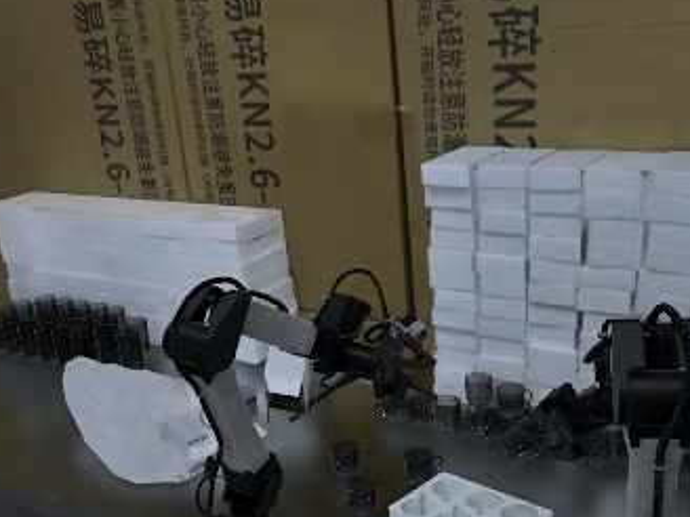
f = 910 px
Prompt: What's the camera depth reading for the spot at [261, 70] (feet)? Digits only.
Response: 6.9

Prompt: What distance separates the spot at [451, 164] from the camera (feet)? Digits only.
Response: 5.6

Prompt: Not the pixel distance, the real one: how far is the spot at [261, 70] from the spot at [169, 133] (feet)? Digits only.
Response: 1.2

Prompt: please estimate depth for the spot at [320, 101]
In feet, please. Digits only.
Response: 6.7

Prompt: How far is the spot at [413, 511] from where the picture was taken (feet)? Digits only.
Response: 4.7

